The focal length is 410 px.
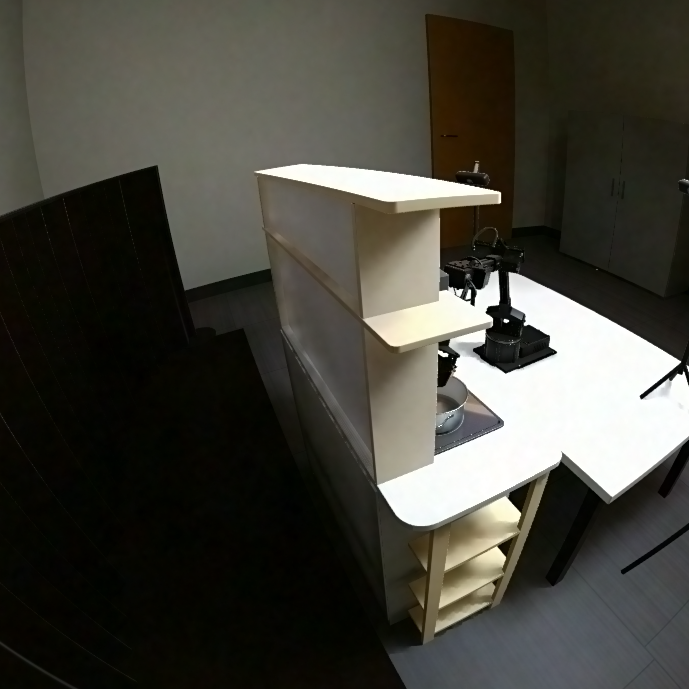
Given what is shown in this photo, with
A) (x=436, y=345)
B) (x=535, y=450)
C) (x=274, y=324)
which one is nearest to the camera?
(x=436, y=345)

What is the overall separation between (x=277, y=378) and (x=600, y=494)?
4.884 ft

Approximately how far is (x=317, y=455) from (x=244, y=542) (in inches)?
14.80

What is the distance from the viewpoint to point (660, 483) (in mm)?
1042

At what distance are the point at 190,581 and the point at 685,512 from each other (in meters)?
1.575

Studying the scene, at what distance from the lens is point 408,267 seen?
0.428 meters

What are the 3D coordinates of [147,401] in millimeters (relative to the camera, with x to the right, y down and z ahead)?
(-961, 256, 1814)

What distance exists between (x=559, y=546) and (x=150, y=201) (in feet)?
7.500

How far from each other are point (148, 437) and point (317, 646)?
1.144 metres

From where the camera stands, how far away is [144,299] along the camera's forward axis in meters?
1.926

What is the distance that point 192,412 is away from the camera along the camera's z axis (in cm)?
169.9

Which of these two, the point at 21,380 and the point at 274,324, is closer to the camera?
the point at 21,380

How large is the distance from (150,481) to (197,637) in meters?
0.670

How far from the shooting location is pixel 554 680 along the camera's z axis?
61.3cm

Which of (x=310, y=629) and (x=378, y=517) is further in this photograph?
(x=310, y=629)

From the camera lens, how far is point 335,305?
0.588 meters

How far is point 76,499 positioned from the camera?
37.88 inches

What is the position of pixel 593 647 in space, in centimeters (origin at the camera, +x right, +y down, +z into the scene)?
(59.5, 72.6, 65.5)

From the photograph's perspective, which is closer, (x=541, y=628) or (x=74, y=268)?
(x=541, y=628)

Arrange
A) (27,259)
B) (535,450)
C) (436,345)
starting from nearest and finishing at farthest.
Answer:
(436,345) → (535,450) → (27,259)

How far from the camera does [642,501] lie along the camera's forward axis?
100.1cm

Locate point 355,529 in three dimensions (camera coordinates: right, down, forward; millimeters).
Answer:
(20, 403, 827)

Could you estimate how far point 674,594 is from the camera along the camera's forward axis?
0.697 meters
